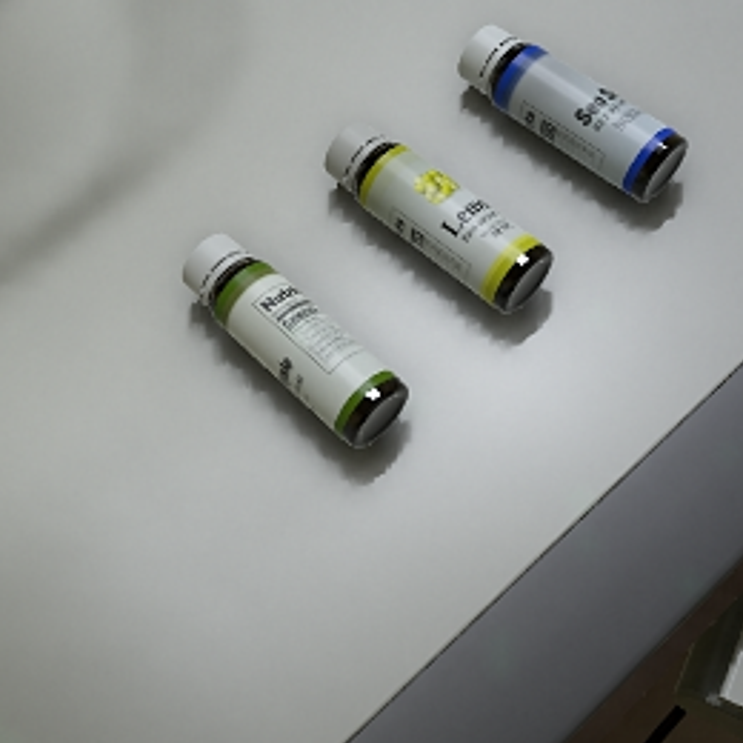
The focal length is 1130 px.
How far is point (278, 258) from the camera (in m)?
0.366
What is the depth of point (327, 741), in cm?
28.8
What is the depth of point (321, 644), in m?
0.301
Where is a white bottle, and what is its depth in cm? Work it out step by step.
Position in the image: (461, 215)
Opposite edges: (366, 161), (536, 289)
Span in pixels = sqrt((536 - 366)^2 + (289 - 161)^2) = 213 px
Real span: about 6.6 cm
Distance = focal length * real span / span in pixels = 1130 * 6.6 / 213 = 35.0 cm
